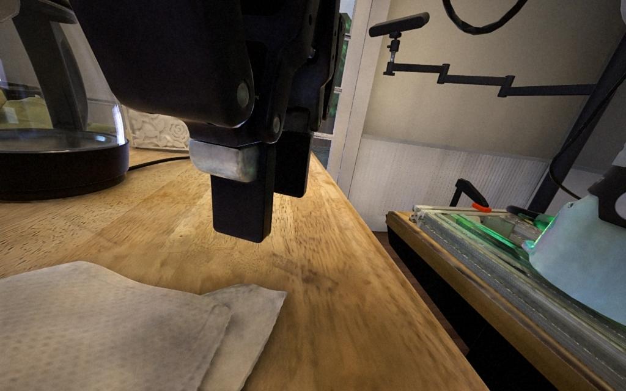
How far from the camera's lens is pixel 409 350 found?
0.464ft

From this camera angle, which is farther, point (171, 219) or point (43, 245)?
point (171, 219)

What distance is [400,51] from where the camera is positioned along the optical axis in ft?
5.272

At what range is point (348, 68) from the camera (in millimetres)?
1584

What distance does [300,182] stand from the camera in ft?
0.414

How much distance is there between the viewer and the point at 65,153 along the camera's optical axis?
0.236 metres

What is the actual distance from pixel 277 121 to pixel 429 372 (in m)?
0.166

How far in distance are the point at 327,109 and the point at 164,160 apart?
0.398m

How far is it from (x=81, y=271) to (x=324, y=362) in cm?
16.8

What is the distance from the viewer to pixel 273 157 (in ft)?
0.244

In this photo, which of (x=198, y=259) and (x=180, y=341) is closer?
(x=180, y=341)

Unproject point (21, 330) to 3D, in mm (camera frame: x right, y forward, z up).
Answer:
(-137, 101, -64)

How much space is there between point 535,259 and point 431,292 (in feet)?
0.532

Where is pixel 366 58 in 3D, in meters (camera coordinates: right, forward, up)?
(0.388, 1.564, 0.996)

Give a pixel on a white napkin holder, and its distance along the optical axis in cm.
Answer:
(160, 125), 47.9 cm

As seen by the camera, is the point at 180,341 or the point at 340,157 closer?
the point at 180,341

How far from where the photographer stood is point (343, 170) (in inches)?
73.62

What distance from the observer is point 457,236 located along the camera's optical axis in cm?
36.6
